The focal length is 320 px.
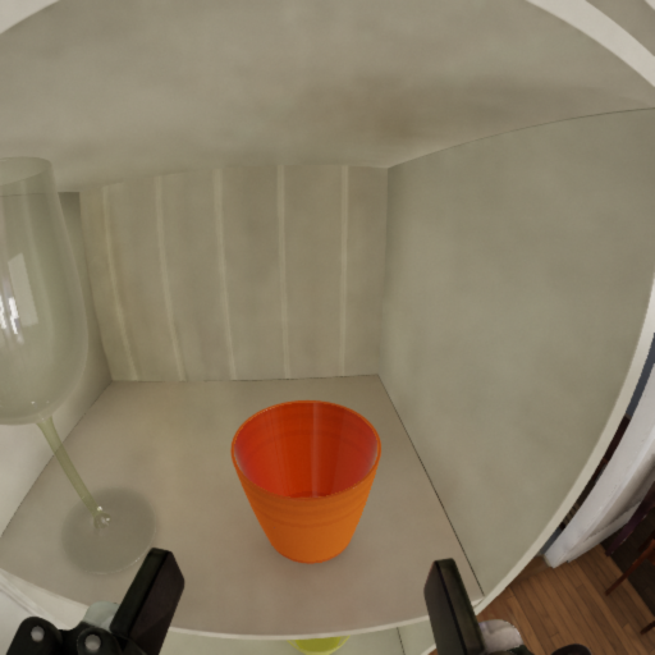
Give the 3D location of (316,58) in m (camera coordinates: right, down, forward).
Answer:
(-0.003, -0.074, 0.067)

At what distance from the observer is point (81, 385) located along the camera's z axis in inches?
11.09

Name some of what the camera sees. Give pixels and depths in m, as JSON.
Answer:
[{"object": "clear wine glass", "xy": [92, 537], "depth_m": 0.146}, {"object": "orange cup", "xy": [312, 512], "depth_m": 0.124}]

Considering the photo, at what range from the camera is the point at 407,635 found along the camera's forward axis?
0.23 meters

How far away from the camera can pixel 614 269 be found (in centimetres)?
7.3

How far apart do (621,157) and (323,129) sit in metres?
0.14

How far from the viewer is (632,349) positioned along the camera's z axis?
67 mm

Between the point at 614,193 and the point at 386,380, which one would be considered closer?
the point at 614,193

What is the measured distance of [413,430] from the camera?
26.7 cm

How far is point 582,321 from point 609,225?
0.04 metres

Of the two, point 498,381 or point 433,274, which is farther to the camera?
point 433,274

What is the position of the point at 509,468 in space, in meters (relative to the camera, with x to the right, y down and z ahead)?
(0.090, 0.070, 0.130)

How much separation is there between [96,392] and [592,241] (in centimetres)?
44.8

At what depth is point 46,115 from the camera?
63mm

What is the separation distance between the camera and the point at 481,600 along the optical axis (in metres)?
0.13

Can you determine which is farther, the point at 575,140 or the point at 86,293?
the point at 86,293

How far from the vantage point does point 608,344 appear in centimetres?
7.8

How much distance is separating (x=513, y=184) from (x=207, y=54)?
0.434 feet
